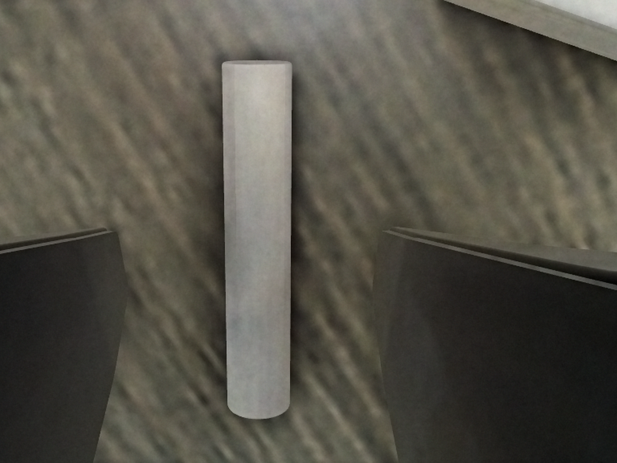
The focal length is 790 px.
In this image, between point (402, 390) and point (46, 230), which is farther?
point (46, 230)

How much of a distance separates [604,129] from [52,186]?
7.6 centimetres

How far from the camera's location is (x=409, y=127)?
0.107 m

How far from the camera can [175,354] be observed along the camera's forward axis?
0.115 metres

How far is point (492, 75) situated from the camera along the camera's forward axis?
106mm

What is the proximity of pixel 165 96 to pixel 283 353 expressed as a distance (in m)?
0.038

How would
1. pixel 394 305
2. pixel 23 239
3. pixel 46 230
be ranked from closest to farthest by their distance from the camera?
1. pixel 23 239
2. pixel 394 305
3. pixel 46 230

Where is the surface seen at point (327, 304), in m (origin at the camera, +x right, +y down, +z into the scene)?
(0.003, 0.010, 0.114)

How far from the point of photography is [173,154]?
4.21 inches

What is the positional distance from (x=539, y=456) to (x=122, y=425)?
84 mm

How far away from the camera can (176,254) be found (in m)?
0.111

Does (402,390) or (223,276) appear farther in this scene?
(223,276)

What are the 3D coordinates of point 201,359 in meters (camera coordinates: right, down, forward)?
(-0.016, 0.019, 0.115)

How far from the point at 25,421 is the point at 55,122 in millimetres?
52

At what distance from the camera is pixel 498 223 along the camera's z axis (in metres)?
0.112

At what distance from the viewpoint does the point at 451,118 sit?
10.7 centimetres

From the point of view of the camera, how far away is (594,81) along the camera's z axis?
107 millimetres
